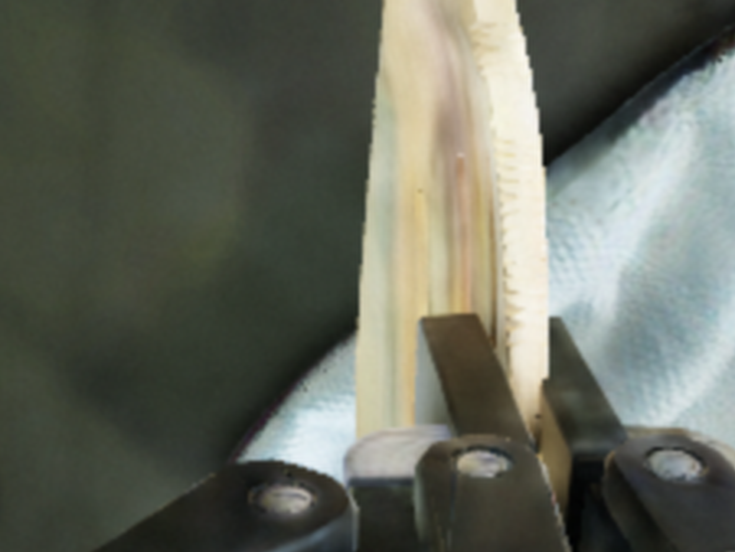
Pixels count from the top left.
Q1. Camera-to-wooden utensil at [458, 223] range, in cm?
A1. 18.0cm.

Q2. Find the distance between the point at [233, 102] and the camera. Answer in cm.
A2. 54.8cm.

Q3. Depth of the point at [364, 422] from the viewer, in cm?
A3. 20.3cm.

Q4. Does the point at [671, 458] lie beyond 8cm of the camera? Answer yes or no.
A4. Yes.

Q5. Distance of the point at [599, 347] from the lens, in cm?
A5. 59.5cm.

